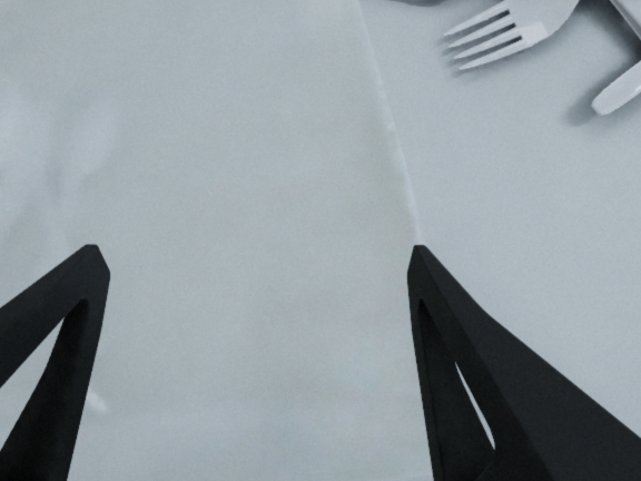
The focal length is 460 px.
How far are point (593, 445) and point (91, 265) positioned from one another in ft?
0.390

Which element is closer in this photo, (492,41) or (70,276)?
(70,276)

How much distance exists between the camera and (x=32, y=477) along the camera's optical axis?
0.356ft

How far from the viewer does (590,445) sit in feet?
0.230

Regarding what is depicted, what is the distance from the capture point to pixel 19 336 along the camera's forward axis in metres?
0.095

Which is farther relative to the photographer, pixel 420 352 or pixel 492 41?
pixel 492 41

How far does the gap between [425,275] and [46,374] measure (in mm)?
101

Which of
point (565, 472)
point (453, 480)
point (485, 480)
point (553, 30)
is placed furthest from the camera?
point (553, 30)

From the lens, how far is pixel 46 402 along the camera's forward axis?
0.376ft

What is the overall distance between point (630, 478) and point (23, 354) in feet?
0.362

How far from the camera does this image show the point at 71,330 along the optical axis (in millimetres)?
121

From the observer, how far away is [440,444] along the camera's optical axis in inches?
4.51

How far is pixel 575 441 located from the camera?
0.232ft

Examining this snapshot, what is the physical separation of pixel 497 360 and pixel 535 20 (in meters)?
0.174

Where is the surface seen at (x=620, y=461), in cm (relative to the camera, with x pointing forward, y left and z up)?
(6.8, -4.2, -3.1)

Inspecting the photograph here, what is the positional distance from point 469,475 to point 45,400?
106 millimetres

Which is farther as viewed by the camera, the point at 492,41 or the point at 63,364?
the point at 492,41

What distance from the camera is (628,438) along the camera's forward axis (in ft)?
0.235

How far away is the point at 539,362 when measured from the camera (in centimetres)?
8.6

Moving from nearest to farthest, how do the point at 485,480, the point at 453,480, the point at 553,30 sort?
the point at 485,480, the point at 453,480, the point at 553,30

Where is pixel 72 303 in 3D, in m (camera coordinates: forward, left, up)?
(0.115, 0.063, -0.016)

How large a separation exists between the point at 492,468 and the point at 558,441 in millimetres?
18

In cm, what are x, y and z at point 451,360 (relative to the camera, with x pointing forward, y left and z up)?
(12.2, -3.4, -3.1)
